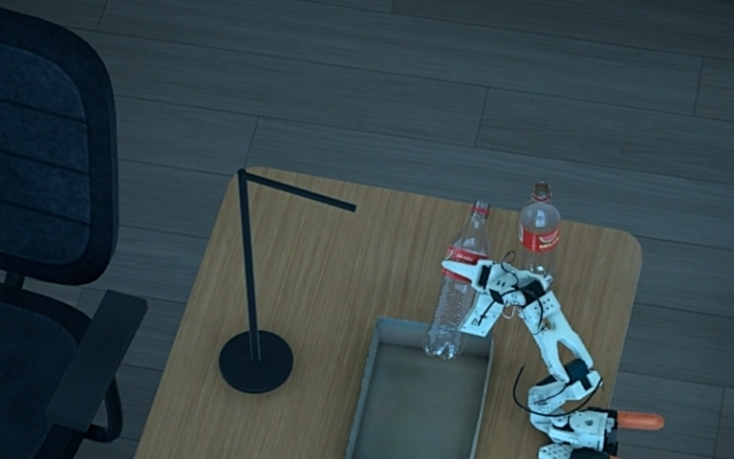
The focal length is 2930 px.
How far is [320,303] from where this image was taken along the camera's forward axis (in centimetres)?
473.1

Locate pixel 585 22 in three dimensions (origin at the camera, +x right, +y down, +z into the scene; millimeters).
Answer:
(455, -431, 6102)

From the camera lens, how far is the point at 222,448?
4559mm

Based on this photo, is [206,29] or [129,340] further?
[206,29]

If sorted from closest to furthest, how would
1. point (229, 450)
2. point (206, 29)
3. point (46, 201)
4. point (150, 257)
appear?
point (229, 450) → point (46, 201) → point (150, 257) → point (206, 29)

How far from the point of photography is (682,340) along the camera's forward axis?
558.9cm

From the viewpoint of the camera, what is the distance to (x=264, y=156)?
19.320 ft

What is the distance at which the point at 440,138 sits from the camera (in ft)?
19.39

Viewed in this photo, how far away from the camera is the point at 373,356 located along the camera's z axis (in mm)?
4633

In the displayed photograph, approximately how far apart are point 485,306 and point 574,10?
1804 millimetres

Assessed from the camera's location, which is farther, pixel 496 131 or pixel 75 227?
pixel 496 131

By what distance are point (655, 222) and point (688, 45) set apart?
1.563 feet

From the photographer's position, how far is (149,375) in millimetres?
5557

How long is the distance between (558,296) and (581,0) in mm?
1533

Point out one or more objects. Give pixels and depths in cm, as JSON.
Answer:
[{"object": "clear bottle", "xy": [535, 241], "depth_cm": 461.1}]

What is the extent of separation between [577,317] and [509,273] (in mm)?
347

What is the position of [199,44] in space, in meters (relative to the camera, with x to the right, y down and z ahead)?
(-0.348, -0.384, 6.079)

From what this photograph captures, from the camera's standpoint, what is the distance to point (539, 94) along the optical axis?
19.622 feet
